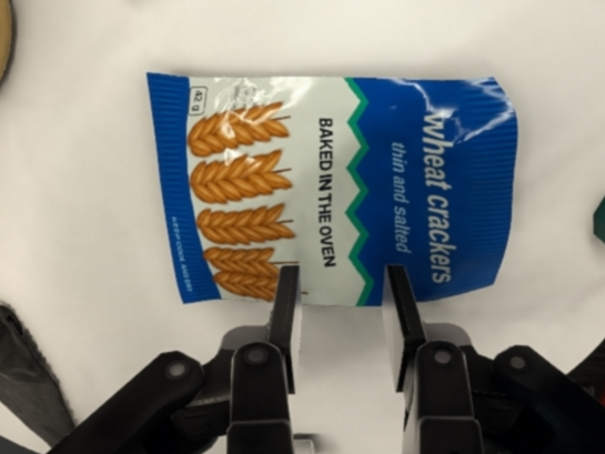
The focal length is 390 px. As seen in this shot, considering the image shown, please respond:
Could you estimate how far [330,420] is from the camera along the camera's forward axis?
298 millimetres

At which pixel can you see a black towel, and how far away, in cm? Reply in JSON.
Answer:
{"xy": [2, 346], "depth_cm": 26.9}

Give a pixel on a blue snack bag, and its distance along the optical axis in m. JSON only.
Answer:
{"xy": [421, 158], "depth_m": 0.147}

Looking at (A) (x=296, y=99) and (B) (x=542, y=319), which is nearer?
(A) (x=296, y=99)

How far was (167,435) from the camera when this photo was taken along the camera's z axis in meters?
0.087

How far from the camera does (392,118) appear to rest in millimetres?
144

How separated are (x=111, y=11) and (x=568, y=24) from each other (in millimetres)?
247

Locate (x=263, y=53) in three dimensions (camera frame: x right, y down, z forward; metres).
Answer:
(-0.020, -0.084, 0.174)

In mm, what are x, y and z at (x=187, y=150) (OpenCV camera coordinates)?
(-54, -35, 172)

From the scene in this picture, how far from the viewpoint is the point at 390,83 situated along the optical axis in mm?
137

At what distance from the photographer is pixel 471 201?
154 mm

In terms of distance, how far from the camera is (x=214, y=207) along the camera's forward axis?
0.178 m

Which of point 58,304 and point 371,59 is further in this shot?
point 58,304

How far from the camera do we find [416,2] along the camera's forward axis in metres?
0.156

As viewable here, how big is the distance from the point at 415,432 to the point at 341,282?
13.6 cm

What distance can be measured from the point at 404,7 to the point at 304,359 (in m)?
0.229

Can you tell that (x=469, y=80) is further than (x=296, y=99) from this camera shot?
No

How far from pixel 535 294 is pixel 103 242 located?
0.957 feet

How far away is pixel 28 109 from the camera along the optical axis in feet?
0.639
